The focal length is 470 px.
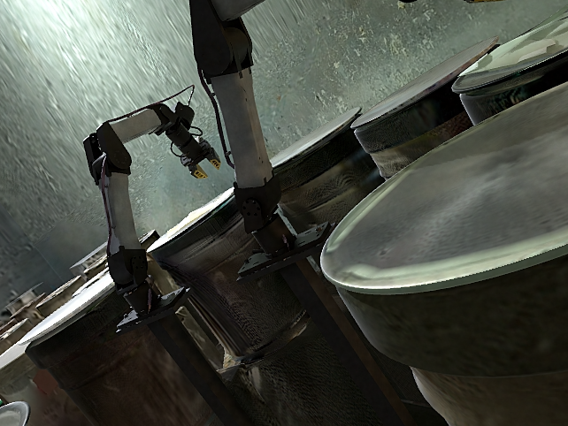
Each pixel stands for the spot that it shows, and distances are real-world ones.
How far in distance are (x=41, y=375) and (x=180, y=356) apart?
27.47 inches

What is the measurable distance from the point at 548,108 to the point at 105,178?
3.053 feet

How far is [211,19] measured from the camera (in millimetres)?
706

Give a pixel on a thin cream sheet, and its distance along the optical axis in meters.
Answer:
(196, 213), 1.485 meters

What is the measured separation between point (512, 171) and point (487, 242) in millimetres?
133

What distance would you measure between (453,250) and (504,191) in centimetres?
9.2

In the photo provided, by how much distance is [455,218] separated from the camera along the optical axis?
38.9 centimetres

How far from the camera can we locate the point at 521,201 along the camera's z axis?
1.148 ft

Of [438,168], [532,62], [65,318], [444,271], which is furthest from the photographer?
[65,318]

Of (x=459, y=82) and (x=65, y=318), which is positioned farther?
(x=65, y=318)

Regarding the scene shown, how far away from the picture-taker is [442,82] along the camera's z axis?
3.274 feet

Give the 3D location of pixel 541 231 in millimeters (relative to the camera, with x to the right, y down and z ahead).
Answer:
(153, 11, 288)

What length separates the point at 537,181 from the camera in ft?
1.206

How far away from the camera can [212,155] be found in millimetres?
1426

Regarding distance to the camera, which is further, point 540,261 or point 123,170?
point 123,170

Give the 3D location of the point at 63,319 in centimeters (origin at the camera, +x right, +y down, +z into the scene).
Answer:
(-54.4, 26.3, 114.0)

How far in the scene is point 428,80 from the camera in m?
1.173

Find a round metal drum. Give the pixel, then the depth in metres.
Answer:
(449, 207), 0.423 metres

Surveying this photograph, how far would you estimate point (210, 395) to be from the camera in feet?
3.706
